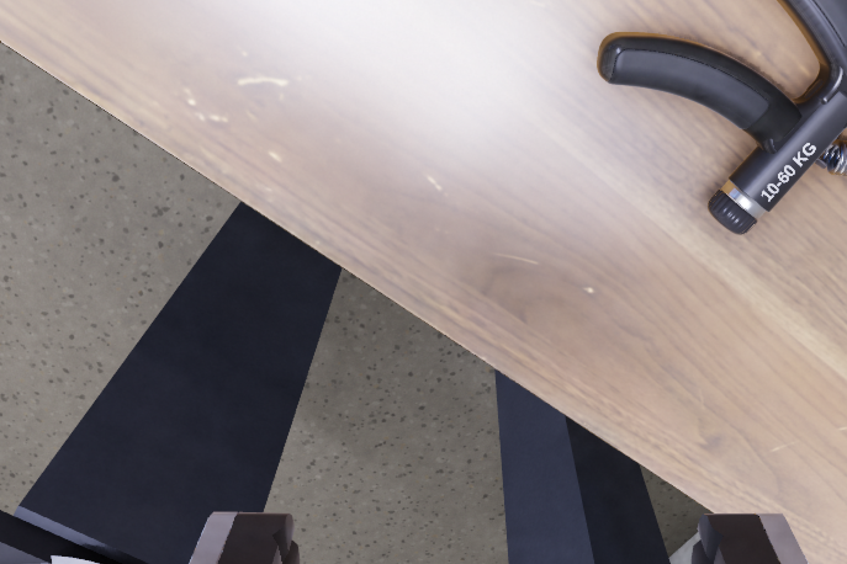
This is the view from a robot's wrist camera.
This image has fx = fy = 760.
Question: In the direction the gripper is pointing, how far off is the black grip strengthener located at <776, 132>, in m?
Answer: 0.21

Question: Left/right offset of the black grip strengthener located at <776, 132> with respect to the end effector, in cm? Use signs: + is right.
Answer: 12

